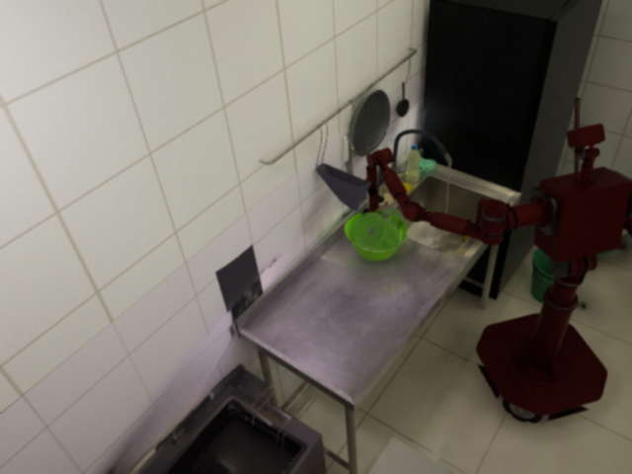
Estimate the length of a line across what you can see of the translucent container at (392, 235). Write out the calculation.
Real size ≈ 21.0 cm
Opposite edges: (351, 229), (397, 229)
Size in the image = 397 − 351 = 46 px
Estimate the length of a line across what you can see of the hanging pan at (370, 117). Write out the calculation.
Real size ≈ 30.6 cm
Opposite edges: (361, 156), (378, 90)
Size in the image = √((378 − 361)² + (156 − 90)²) = 68 px
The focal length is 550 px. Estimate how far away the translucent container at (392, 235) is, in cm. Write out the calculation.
Depth = focal length × real size / size in the image = 550 × 21.0 / 46 = 251.1 cm
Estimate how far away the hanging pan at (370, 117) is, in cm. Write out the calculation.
Depth = focal length × real size / size in the image = 550 × 30.6 / 68 = 247.5 cm
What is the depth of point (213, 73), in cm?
164.5
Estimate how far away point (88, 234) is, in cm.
148.3
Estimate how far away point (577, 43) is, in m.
2.600
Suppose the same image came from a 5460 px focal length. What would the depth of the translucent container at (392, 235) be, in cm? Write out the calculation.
Depth = focal length × real size / size in the image = 5460 × 21.0 / 46 = 2492.6 cm
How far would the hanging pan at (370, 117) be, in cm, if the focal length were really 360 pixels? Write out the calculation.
Depth = focal length × real size / size in the image = 360 × 30.6 / 68 = 162.0 cm
